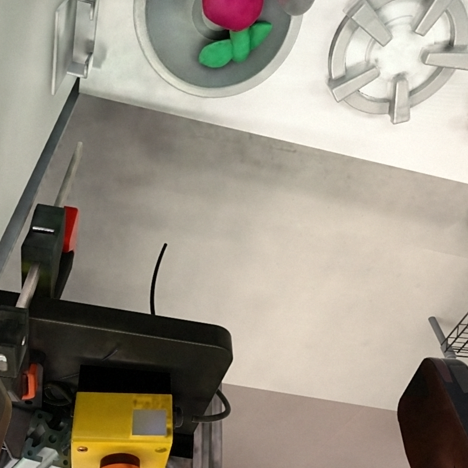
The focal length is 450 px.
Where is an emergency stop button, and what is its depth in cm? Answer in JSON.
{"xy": [119, 432], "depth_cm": 32.1}
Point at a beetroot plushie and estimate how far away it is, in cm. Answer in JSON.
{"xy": [232, 0], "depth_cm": 40.6}
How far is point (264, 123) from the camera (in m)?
0.510
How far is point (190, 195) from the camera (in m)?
1.124
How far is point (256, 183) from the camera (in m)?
1.097
